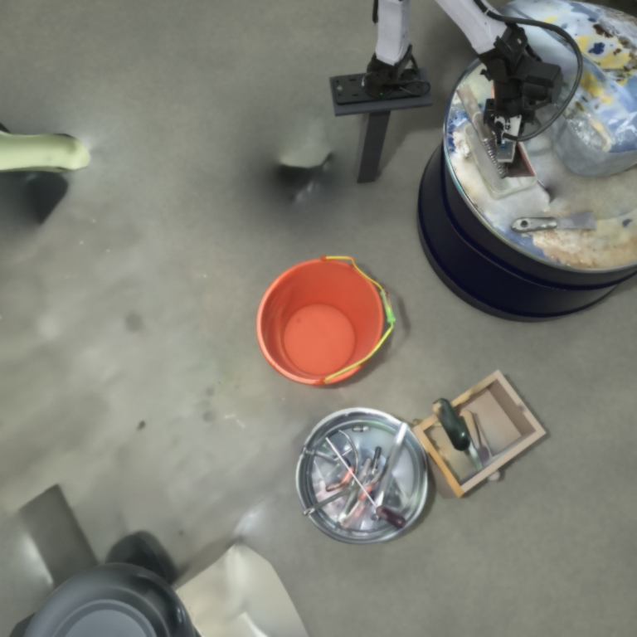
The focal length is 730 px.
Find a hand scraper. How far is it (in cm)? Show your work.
Location: (576, 219)
Edges: (510, 225), (594, 219)
Size in pixels = sqrt((594 - 510)^2 + (225 - 219)^2) = 84 px
Physical size: about 19.0 cm
Distance = focal length * physical size / size in pixels = 730 * 19.0 / 84 = 165.1 cm
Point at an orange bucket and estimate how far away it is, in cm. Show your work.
Location: (325, 338)
Edges: (275, 369), (364, 273)
Size in pixels = sqrt((364 - 275)^2 + (369 - 273)^2) = 131 px
Physical size: about 31.9 cm
Distance = focal length * physical size / size in pixels = 730 * 31.9 / 131 = 177.8 cm
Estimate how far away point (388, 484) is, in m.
1.738
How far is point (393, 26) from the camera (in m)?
1.418
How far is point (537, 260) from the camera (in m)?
1.566
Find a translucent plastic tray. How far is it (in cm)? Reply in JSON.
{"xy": [495, 188], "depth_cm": 161.1}
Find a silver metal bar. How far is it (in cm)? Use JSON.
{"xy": [399, 440], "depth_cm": 169.6}
